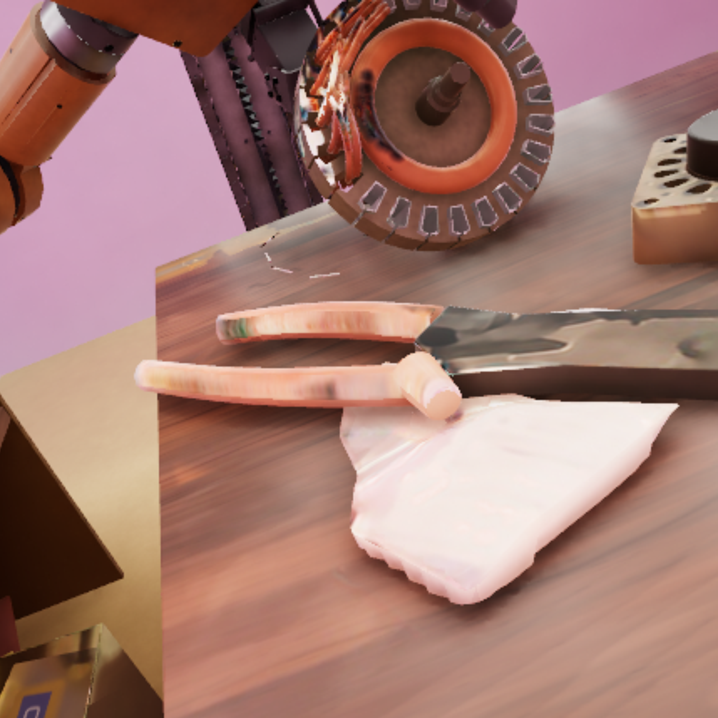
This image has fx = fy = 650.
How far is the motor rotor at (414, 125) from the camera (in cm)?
30.9
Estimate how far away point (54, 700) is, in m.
0.881
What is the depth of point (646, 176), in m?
0.249
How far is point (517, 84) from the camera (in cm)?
29.9
